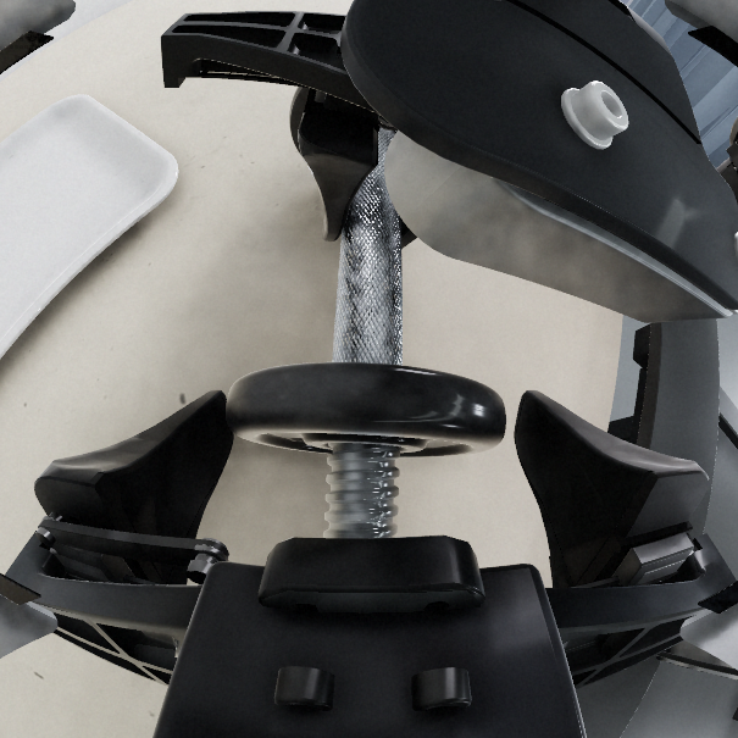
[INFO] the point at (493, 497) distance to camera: 18 cm.
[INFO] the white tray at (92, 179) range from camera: 17 cm.
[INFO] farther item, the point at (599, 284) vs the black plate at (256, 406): The black plate at (256, 406).
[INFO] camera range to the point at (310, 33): 7 cm.
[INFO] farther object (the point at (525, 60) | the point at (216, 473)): The point at (216, 473).
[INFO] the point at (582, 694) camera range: 12 cm.
